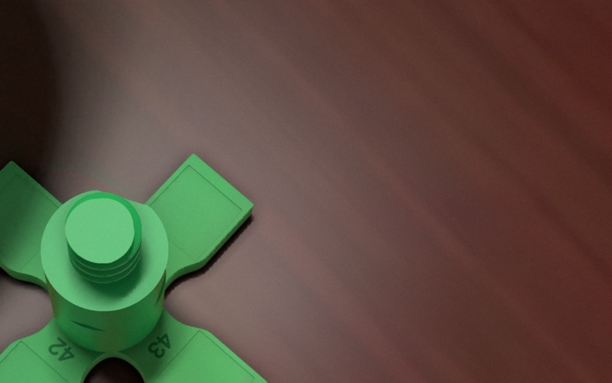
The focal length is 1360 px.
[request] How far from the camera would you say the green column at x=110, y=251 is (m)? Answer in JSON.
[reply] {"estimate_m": 0.423}
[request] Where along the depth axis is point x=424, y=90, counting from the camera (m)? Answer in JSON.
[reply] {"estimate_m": 0.570}
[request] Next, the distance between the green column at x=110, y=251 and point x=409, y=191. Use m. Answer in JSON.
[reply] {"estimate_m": 0.169}
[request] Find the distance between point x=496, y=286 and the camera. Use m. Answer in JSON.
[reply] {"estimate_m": 0.547}
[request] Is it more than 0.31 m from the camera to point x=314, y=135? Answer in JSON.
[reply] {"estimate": true}
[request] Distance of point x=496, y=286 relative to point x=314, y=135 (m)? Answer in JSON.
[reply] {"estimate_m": 0.096}
